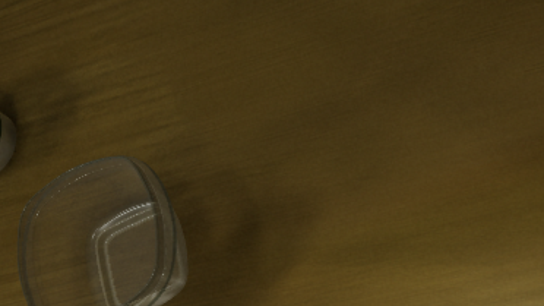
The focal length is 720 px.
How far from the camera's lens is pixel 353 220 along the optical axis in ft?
1.642

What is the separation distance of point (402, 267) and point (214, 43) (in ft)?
0.798

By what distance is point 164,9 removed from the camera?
627 mm

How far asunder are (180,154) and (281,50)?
0.115 m

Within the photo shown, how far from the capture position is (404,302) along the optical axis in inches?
18.49

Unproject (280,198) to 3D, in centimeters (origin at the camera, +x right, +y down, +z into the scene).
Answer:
(0.6, 3.3, 52.7)

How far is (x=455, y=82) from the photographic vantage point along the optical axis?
50.3 cm

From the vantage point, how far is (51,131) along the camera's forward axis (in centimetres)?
63.3

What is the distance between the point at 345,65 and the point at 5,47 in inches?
13.69

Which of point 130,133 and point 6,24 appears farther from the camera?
point 6,24

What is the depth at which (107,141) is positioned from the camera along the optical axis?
0.606 m

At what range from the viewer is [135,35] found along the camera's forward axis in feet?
2.070

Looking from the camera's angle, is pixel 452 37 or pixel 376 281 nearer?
pixel 376 281

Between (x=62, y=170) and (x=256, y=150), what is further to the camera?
(x=62, y=170)

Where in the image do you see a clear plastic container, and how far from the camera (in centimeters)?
(101, 223), 56.7 centimeters

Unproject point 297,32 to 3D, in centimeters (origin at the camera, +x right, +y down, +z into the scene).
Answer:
(2.0, -9.4, 56.6)

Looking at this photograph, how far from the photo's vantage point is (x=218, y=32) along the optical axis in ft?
1.957

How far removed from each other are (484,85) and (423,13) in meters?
0.074
